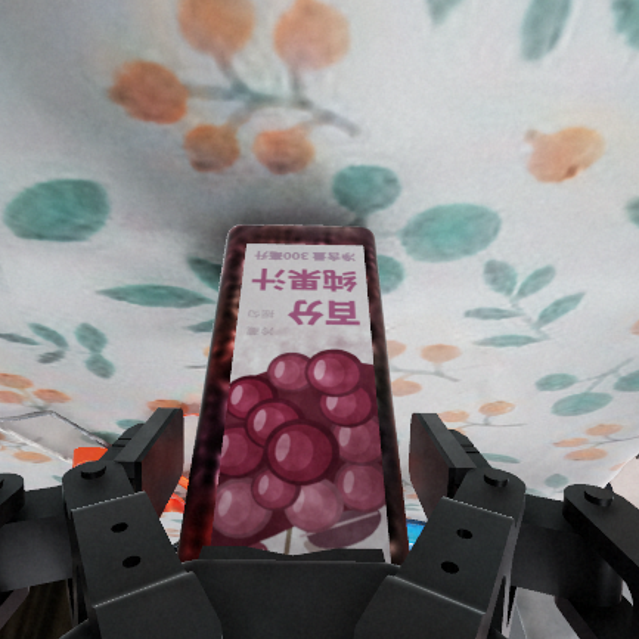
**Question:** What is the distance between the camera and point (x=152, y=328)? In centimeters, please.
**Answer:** It's roughly 23.4 centimeters from the lens.

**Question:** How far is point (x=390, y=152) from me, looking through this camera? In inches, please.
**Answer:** I'd say 5.9 inches.

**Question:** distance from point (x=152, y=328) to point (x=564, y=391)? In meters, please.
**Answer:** Roughly 0.240 meters.

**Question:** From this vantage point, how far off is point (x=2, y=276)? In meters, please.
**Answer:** Around 0.200 meters.

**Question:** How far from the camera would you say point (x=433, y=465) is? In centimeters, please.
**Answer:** I'd say 12.5 centimeters.

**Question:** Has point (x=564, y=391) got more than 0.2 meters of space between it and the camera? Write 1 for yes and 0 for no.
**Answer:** 1

